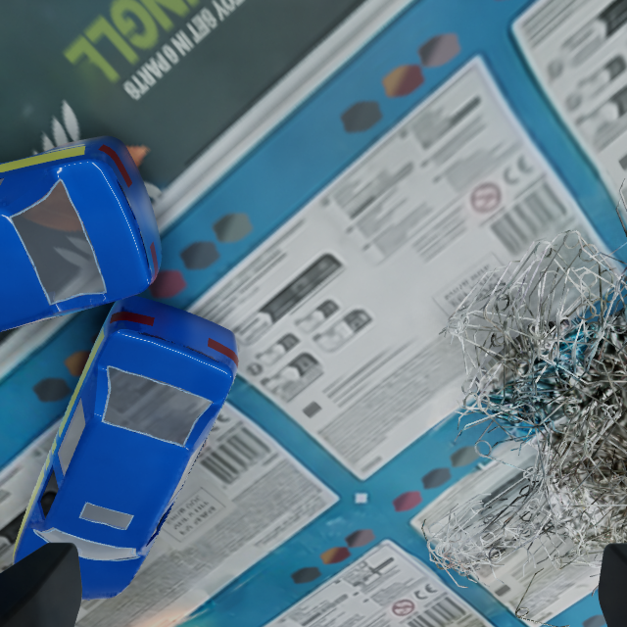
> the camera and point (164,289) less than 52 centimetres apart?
Yes.
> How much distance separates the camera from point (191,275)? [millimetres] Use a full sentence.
The estimated depth of point (191,275) from the camera is 230 millimetres.
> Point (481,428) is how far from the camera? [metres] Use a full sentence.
The depth of point (481,428) is 0.280 metres.
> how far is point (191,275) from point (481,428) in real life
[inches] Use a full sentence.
The Euclidean distance from point (481,428) to point (191,275) measures 5.4 inches.
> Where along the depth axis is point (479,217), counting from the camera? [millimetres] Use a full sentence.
Point (479,217) sits 240 millimetres from the camera.
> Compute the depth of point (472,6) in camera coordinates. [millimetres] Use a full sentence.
From the lens, point (472,6) is about 201 millimetres away.
